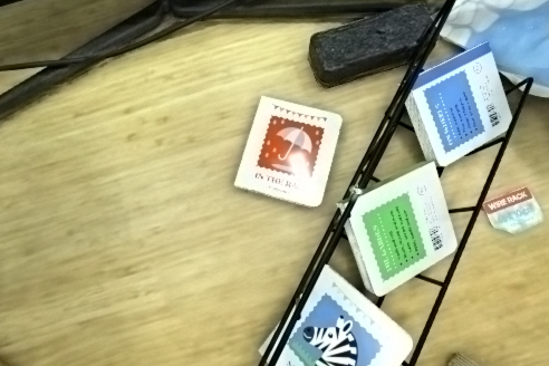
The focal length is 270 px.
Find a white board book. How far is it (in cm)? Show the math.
Location: (397, 210)
Opposite edges: (384, 179), (416, 274)
Size in the image = √((416 - 384)² + (274 - 179)²) = 100 px
True size ≈ 9.0 cm
Depth = focal length × true size / size in the image = 270 × 9.0 / 100 = 24.3 cm
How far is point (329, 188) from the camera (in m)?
0.281
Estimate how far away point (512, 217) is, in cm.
26.6
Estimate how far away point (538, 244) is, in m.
0.262
